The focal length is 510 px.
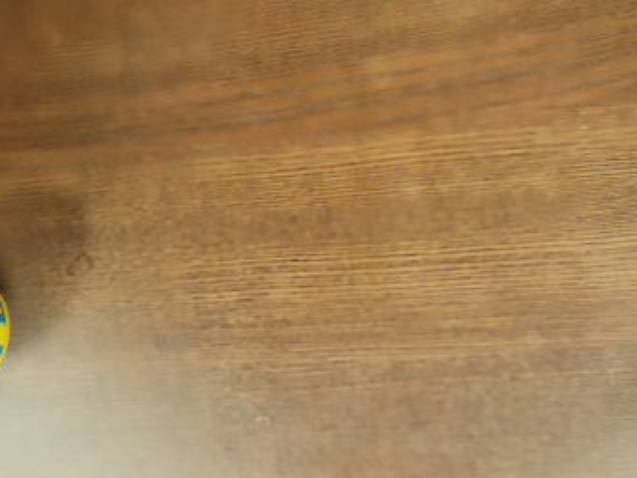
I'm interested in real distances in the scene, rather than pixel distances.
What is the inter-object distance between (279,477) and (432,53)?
0.198 metres

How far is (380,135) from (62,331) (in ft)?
0.572

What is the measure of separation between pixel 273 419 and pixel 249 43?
0.170 m

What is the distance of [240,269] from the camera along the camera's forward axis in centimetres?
23.1

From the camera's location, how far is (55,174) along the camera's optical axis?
23.9 centimetres

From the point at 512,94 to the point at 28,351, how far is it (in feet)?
0.824

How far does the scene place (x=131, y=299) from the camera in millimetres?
237

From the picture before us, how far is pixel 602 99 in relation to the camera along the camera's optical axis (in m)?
0.212

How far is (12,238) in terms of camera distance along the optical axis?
0.243 metres

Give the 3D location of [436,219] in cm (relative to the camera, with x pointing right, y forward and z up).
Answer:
(5.0, 22.1, 0.9)

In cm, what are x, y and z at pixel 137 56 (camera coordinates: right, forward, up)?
(-8.6, 23.3, 8.7)

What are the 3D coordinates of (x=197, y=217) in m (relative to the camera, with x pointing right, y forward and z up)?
(-0.056, 0.232, 0.011)

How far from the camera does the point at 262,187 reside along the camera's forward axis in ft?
0.750

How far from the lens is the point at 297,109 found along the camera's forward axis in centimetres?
22.6

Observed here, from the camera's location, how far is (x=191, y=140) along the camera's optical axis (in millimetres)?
232

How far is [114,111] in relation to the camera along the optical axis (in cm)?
23.5
